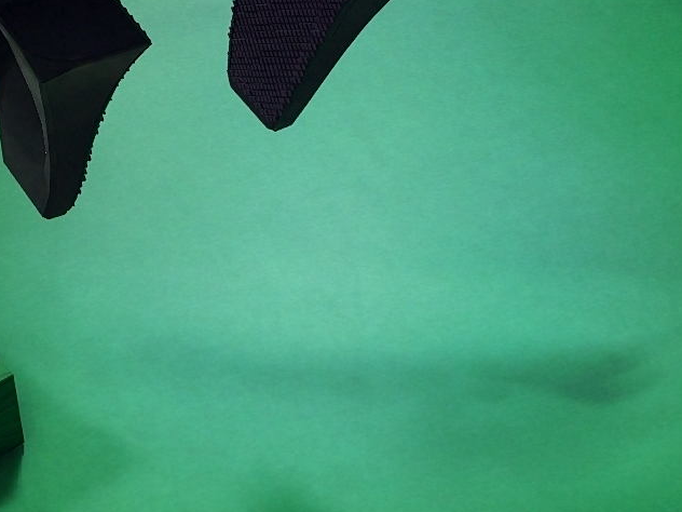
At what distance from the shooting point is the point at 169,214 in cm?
54.9

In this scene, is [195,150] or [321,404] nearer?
[321,404]

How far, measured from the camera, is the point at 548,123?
58.9 cm

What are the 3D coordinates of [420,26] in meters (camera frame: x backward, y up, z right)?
(-0.620, 0.074, 0.025)

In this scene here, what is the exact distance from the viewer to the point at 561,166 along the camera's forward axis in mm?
575

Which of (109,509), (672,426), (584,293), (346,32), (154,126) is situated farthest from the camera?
(154,126)

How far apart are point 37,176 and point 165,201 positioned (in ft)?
0.446

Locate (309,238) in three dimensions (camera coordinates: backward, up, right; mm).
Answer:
(-545, 5, -9)

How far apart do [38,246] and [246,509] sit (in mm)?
108

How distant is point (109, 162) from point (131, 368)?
0.268ft

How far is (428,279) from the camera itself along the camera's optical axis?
1.765 feet

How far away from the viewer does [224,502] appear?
1.568 feet

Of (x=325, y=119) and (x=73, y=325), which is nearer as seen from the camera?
(x=73, y=325)

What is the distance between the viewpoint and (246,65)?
0.457m

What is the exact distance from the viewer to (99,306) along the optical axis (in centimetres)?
52.2

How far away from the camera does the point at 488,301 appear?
53.4cm

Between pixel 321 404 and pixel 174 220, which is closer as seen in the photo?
pixel 321 404

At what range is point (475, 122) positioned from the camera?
0.587 meters

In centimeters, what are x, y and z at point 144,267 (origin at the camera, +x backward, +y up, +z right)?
(-53.4, -0.3, -5.4)

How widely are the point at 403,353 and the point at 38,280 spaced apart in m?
0.102

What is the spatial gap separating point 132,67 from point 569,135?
0.445 ft

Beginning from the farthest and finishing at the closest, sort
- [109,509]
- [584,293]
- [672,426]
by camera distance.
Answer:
[584,293] > [672,426] > [109,509]

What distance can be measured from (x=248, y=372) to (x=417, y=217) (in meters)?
0.078
